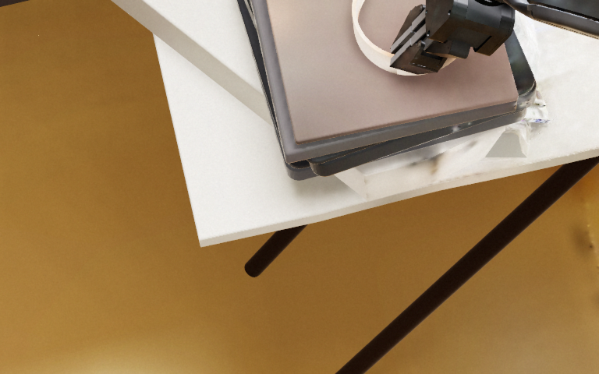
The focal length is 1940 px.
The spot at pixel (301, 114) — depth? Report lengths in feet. I'd say 5.2 feet.
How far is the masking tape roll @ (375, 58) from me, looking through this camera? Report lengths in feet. I'd say 5.3 feet.
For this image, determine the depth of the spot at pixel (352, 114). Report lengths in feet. That's 5.2 feet.
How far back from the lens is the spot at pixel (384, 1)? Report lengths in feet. Its depth is about 5.4 feet.
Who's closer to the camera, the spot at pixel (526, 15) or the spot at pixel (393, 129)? Looks like the spot at pixel (526, 15).
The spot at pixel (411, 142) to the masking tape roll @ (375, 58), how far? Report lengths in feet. About 0.3 feet, straight-line.
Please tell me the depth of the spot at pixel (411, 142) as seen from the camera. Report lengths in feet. Somewhere near 5.4 feet.
